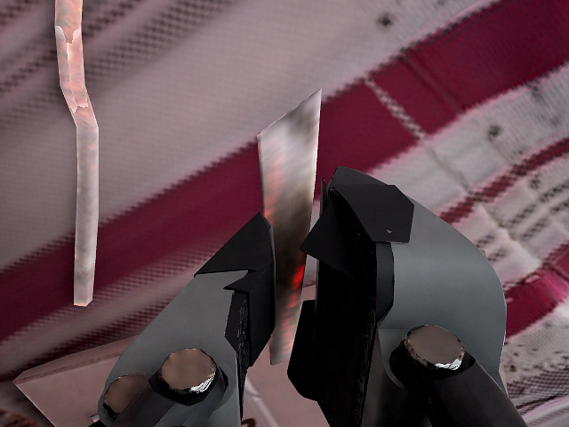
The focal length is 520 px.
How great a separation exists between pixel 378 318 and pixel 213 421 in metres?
0.03

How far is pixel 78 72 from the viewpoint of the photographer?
0.14m

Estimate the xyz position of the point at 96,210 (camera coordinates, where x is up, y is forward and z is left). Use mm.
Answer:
(1, 168, 61)

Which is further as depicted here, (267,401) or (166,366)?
(267,401)

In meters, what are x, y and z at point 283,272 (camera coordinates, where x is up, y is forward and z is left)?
(-0.014, 0.126, 0.000)

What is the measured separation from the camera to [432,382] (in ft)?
0.21

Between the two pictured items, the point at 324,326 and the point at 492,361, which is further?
the point at 324,326

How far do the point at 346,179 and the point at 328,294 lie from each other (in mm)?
23

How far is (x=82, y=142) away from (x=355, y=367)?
0.11 m

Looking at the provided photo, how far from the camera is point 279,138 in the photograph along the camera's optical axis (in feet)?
0.35

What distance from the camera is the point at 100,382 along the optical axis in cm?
20.0

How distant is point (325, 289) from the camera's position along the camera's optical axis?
102mm

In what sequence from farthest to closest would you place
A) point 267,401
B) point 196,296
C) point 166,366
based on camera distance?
point 267,401 → point 196,296 → point 166,366

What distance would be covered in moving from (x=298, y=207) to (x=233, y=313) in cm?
3.4

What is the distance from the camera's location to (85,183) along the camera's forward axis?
161 mm

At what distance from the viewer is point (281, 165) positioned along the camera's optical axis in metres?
0.11

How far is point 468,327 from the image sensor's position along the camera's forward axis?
0.258 feet
